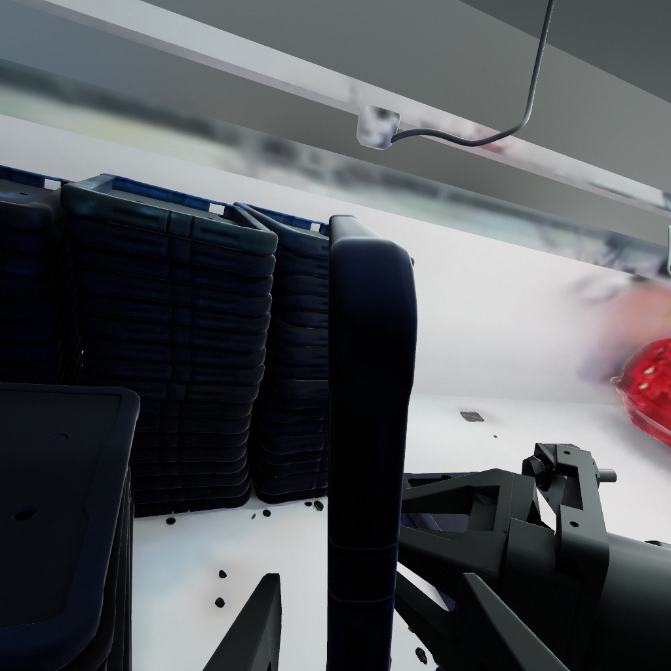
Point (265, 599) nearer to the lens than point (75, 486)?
Yes.
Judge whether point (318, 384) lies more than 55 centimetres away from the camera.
No.
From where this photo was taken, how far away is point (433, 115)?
It's 39.8 centimetres away.
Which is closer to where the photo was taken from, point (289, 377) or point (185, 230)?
point (185, 230)
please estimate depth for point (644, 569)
Looks like 14.8 centimetres.
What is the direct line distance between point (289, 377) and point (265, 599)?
Roughly 33.2 centimetres in a straight line.
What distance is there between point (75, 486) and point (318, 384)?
~23.2 centimetres
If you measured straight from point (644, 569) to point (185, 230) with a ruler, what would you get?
About 30.4 centimetres, straight-line.
